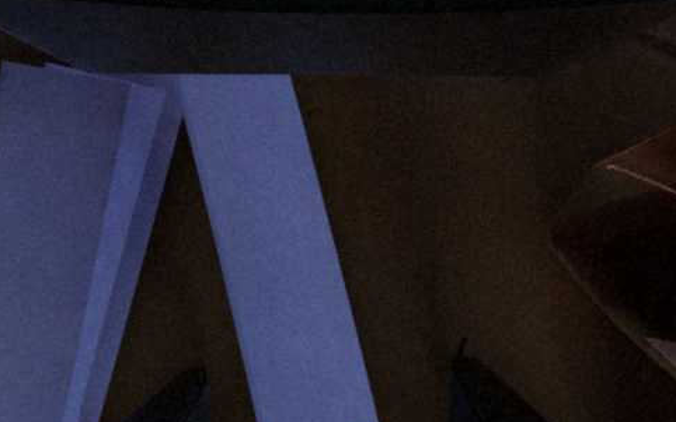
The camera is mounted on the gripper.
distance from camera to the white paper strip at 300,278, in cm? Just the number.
12
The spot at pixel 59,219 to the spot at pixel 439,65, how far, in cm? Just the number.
11
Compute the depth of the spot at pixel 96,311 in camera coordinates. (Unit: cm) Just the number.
12
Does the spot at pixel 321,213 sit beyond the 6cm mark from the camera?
Yes
